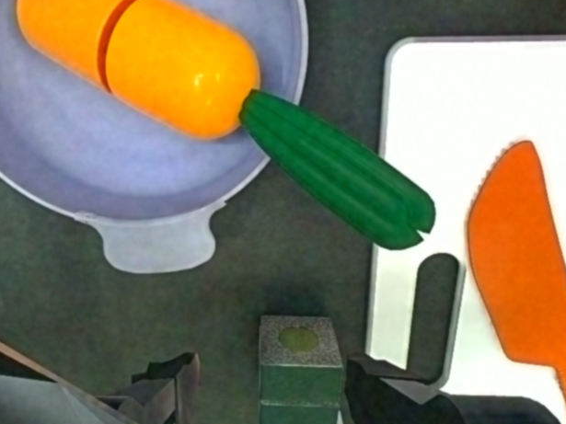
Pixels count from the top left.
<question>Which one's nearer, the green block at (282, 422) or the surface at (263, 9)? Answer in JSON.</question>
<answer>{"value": "surface at (263, 9)"}</answer>
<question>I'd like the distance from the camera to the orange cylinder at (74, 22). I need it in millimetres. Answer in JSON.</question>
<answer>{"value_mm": 128}</answer>
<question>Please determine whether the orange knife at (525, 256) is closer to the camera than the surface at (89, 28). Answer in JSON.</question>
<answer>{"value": false}</answer>
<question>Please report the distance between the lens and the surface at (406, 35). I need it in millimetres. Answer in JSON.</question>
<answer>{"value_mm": 182}</answer>
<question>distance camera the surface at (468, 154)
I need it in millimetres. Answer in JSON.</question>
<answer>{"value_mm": 198}</answer>
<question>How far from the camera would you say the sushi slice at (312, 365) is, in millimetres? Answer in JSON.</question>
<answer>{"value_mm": 199}</answer>
